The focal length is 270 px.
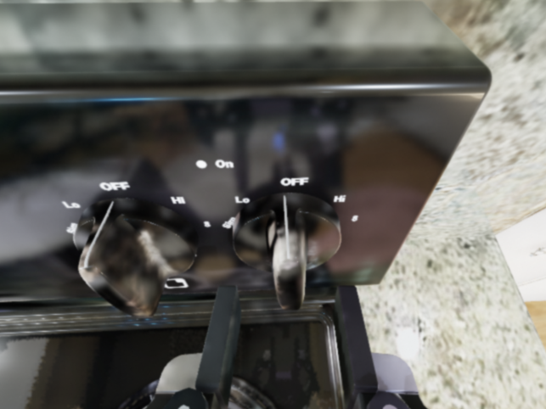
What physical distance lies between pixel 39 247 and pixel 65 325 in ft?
0.80

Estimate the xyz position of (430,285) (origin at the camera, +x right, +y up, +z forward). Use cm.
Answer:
(23.7, -12.2, 39.0)

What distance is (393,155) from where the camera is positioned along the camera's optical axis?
106mm

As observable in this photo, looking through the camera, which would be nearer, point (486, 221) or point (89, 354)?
point (89, 354)

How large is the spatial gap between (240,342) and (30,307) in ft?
0.77

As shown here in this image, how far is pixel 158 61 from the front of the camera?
0.307ft

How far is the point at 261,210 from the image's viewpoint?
116mm

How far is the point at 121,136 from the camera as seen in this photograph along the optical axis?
9.9 cm

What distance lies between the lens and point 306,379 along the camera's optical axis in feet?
0.95

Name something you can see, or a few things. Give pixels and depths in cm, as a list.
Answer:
- range knob (306, 222): 11.6 cm

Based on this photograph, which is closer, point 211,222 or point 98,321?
point 211,222

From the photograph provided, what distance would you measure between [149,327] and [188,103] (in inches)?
12.40

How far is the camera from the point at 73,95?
0.293ft

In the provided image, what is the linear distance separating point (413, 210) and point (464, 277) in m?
0.36

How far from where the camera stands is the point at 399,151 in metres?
0.10

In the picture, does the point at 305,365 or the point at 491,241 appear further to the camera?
the point at 491,241

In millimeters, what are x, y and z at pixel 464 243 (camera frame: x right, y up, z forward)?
(309, -64, 420)

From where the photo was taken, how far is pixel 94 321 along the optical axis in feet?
1.04
